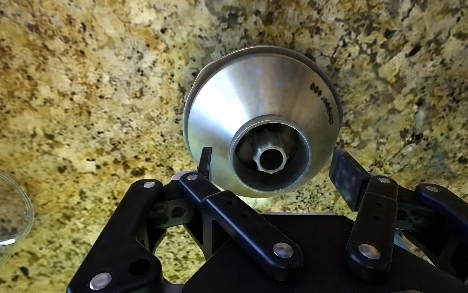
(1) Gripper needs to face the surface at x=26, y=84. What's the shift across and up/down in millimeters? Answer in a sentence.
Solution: Slide 213 millimetres left and 32 millimetres up.
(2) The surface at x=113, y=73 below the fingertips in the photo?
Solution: No.
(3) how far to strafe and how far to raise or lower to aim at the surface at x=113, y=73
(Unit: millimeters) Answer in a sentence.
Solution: I'd say 132 millimetres left and 42 millimetres up.
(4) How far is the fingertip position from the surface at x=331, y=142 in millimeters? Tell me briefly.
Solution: Estimated at 66 millimetres.
